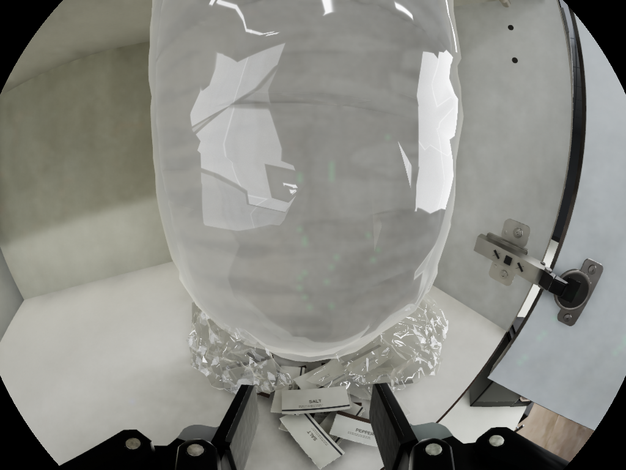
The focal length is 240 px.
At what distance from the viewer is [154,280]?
0.807ft

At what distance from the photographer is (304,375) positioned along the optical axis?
138 millimetres

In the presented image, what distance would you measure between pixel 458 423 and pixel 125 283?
986 millimetres

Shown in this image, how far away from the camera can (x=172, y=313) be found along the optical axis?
19.9cm

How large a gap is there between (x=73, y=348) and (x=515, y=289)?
1.389 ft

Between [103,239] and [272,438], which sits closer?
[272,438]

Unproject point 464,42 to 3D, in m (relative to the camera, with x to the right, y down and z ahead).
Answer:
(0.136, -0.173, 0.131)

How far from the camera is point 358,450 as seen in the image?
0.095 m

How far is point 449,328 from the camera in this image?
178mm

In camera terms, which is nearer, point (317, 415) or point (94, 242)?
point (317, 415)

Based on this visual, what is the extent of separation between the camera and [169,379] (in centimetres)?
13.1

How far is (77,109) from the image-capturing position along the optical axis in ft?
0.494

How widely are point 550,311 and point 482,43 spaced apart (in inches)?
9.08

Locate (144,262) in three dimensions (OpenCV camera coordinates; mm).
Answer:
(-232, 38, 267)

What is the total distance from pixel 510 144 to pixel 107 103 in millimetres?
411

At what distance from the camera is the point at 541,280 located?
0.118 meters

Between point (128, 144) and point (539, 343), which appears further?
point (128, 144)
